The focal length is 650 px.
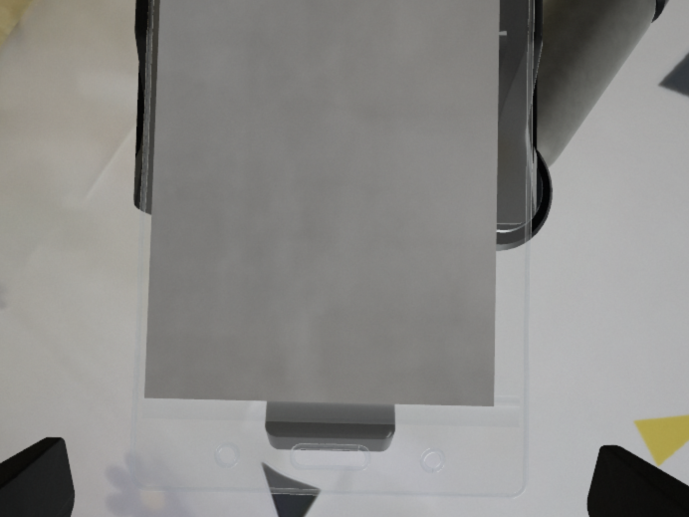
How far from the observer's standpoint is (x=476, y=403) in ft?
0.407

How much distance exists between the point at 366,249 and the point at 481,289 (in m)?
0.023

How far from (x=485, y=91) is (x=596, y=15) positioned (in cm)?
26.8

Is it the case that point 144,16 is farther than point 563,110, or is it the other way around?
point 563,110

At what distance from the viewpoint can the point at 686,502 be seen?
0.087 meters

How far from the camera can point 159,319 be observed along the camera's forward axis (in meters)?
0.124

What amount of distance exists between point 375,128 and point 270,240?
0.030 metres

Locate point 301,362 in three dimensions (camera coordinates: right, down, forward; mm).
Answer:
(-8, 20, 124)

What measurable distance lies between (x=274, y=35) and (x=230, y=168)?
28mm

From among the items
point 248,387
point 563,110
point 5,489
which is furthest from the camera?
point 563,110

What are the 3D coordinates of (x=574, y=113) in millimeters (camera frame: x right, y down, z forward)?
(123, -78, 351)

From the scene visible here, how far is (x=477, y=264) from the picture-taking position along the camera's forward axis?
125mm

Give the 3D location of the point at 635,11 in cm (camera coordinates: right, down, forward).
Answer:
(15.9, -13.5, 35.7)

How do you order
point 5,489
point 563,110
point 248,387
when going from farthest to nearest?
point 563,110
point 248,387
point 5,489

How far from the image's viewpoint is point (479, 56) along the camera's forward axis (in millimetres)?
128

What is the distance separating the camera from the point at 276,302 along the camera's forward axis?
124mm

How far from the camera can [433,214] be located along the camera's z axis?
0.126 metres

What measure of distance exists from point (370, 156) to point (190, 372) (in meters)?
0.054

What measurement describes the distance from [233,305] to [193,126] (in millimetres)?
36

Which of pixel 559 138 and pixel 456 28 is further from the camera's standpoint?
pixel 559 138

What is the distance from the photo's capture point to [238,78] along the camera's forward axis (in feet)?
0.415

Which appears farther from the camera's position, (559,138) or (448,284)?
(559,138)

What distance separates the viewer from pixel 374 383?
0.407 ft
